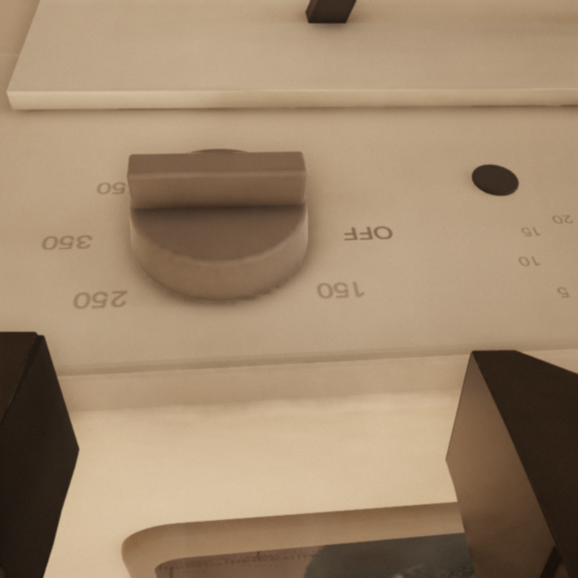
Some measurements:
measured fingertip distance to the oven knob (centimeters)	4.0
forward reach from the fingertips to the point at (x=383, y=325) (centimeters)	3.2
the point at (x=305, y=59) distance from fingertips (centimeters)	12.1
the point at (x=497, y=12) forward offset from fingertips along the gripper's axis (centimeters)	15.8
side offset from the fingertips to the point at (x=497, y=12) (centimeters)	7.2 to the right
